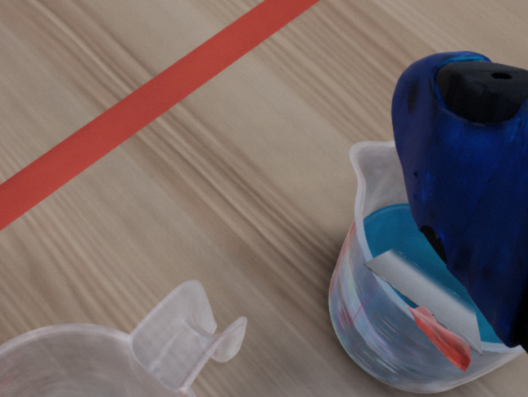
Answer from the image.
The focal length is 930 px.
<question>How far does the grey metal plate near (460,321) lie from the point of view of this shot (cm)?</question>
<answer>33cm.</answer>
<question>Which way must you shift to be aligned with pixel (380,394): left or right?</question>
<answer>Right.</answer>
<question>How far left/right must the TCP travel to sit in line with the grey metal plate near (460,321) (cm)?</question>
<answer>13cm to the right.</answer>
